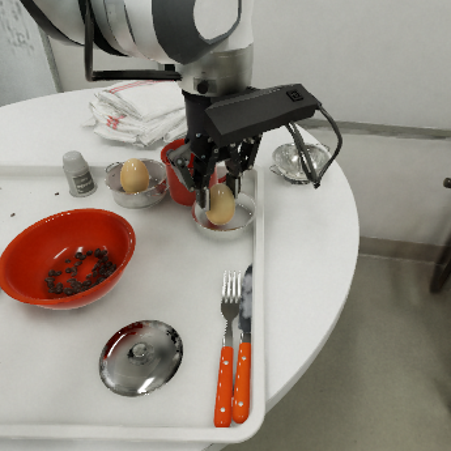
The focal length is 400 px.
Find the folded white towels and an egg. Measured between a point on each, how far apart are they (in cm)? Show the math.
Folded white towels: pixel (105, 119), depth ≈ 78.4 cm
Egg: pixel (220, 209), depth ≈ 56.3 cm
Offset in the image plane ≈ 30.5 cm
Depth offset = 78.4 - 56.3 = 22.1 cm
Distance = sqrt(offset in the image plane^2 + depth offset^2) = sqrt(30.5^2 + 22.1^2) = 37.7 cm
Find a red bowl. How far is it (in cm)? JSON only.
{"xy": [18, 271], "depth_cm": 50.3}
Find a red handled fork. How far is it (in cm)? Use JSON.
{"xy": [221, 400], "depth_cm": 40.2}
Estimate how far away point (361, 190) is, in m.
1.372
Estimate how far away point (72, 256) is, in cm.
55.9
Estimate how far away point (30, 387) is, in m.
0.424
